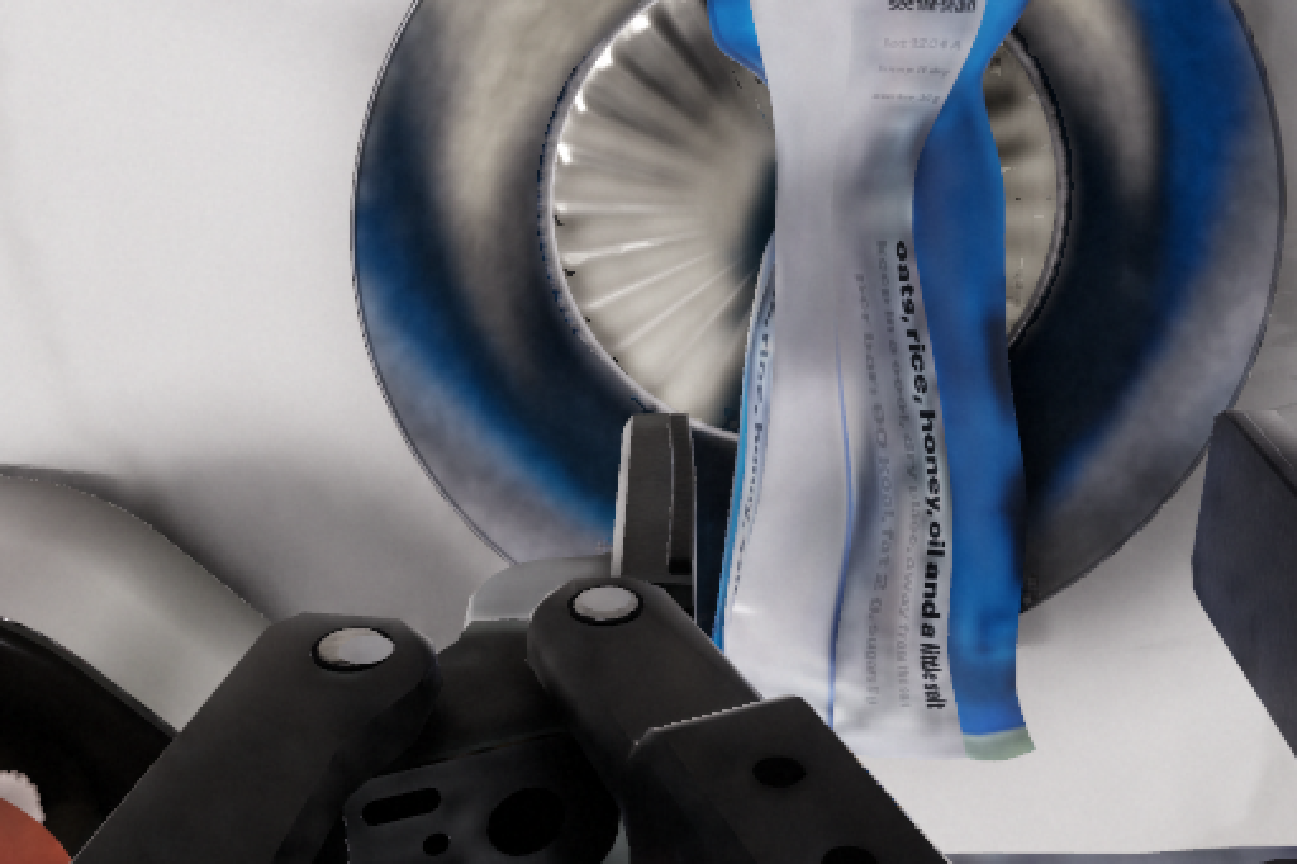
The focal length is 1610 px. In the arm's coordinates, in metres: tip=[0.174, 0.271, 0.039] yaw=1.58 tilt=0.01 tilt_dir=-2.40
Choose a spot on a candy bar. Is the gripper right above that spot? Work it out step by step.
Candy bar: at (887, 140)
Where the gripper would land: (871, 290)
Offset right in the picture ~ 0.002 m
Offset up in the picture ~ 0.021 m
Picture right, in the arm's axes = (cos(yaw), sin(yaw)) = (cos(1.58), sin(1.58)) = (-0.009, 1.000)
Picture up, in the arm's axes = (-sin(yaw), cos(yaw)) = (-1.000, -0.009)
Move = offset right * picture right + offset up * picture up = 0.002 * (-0.009, 1.000) + 0.021 * (-1.000, -0.009) = (-0.021, 0.002) m
Target = tip + move = (0.174, 0.271) + (-0.021, 0.002) = (0.153, 0.273) m
Length of the move = sqrt((-0.021)**2 + 0.002**2) = 0.021 m
Lined up (within 0.02 m)? 0.021 >= 0.02, so no
